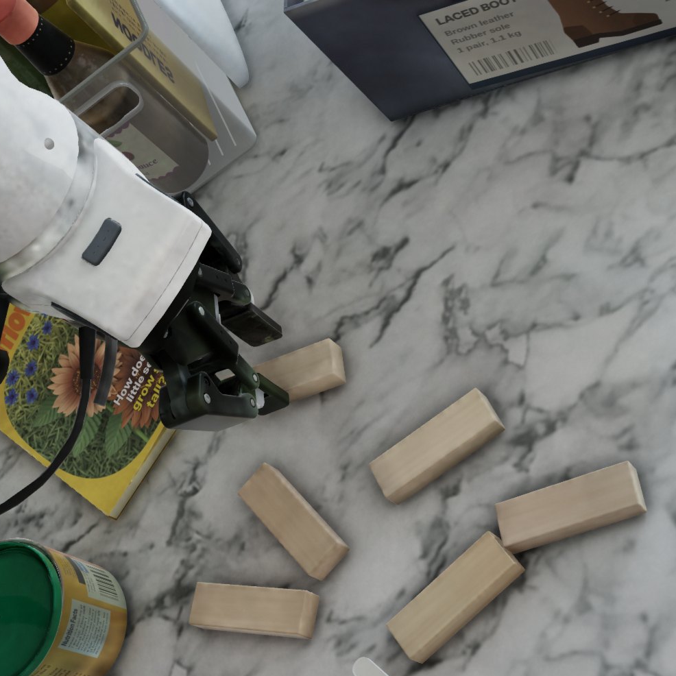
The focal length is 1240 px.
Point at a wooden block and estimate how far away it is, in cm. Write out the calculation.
Pixel: (605, 485)
Edges: (499, 529), (640, 485)
Apparent size = √((640 - 499)² + (529 - 485)²) = 148 px
Physical size ≈ 7.7 cm
Distance from the camera = focal length · physical size / apparent size = 1240 · 7.7 / 148 = 64.5 cm
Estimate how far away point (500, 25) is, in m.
0.707
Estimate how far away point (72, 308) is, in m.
0.530
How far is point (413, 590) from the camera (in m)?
0.678
